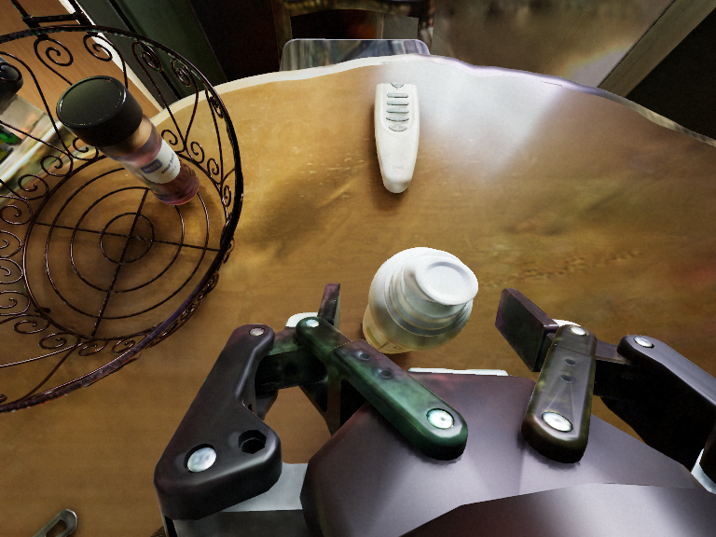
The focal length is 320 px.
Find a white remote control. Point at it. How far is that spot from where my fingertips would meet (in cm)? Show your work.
Where the fingertips would meet: at (416, 294), depth ≈ 17.1 cm
White remote control: at (396, 170), depth ≈ 33.6 cm
Ahead = object depth − fingertip depth = 33.6 − 17.1 = 16.5 cm
Right of the fingertips ≈ 0.9 cm
Down from the fingertips ≈ -11.6 cm
Straight-line distance = √(ahead² + right² + down²) = √(16.5² + 0.9² + (-11.6)²) = 20.2 cm
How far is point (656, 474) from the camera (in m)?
0.07
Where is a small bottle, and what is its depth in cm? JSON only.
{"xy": [180, 185], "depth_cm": 31.5}
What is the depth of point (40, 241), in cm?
34.2
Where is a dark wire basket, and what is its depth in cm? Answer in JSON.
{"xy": [21, 404], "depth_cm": 19.4}
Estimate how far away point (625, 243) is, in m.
0.34
